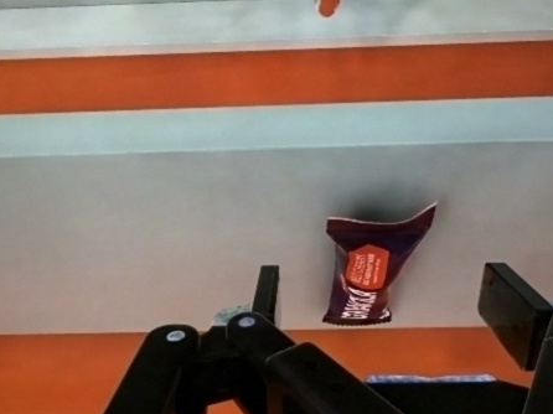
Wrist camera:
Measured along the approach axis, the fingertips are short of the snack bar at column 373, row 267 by 4 centimeters.
